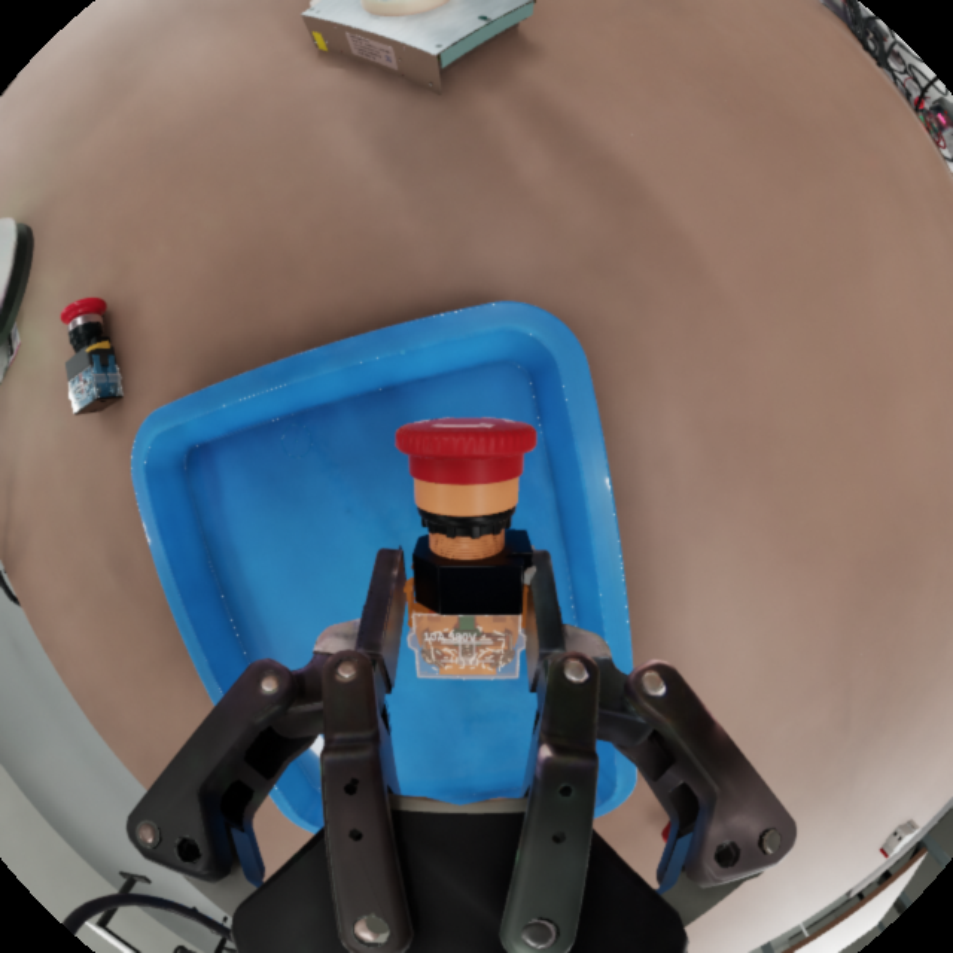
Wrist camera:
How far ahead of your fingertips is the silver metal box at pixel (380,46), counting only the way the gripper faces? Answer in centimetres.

18.7 centimeters

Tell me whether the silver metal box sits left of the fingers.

yep

